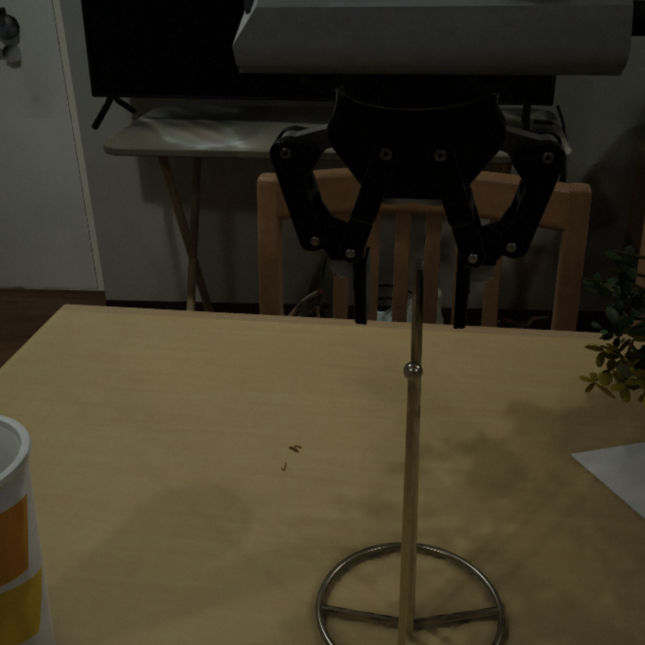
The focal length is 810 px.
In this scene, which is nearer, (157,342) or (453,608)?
(453,608)

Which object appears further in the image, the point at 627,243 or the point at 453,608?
the point at 627,243

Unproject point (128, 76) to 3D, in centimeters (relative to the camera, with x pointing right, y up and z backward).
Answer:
(-48.4, 61.5, -202.6)

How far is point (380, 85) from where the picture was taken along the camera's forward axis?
13.64 inches

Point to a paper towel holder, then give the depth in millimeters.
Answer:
(408, 541), 466 millimeters

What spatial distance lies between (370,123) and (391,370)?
52.5 centimetres

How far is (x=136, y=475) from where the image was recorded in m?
0.725

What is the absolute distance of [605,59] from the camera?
267mm

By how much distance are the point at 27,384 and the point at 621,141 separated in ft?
5.944

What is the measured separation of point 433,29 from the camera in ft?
0.886

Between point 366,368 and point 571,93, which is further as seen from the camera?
point 571,93

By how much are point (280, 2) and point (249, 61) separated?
0.073 ft

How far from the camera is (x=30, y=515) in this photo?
481 millimetres

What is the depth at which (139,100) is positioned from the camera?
224.9 cm

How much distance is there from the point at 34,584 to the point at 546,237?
2042 millimetres

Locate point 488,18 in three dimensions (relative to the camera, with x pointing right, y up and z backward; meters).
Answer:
(0.055, 0.100, -0.267)

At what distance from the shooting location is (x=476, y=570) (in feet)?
1.989

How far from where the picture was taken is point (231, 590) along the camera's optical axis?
600mm
